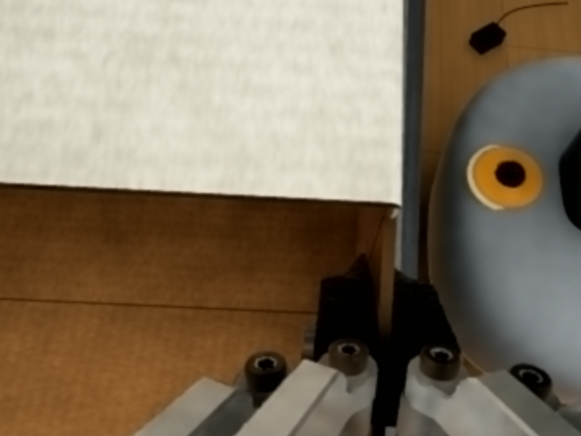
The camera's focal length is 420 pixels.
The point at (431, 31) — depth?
Roughly 108.6 cm from the viewpoint.
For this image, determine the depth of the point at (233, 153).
Looks like 7.9 cm.
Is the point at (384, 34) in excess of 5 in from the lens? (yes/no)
no
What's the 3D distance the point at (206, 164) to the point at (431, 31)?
About 116.2 cm apart.
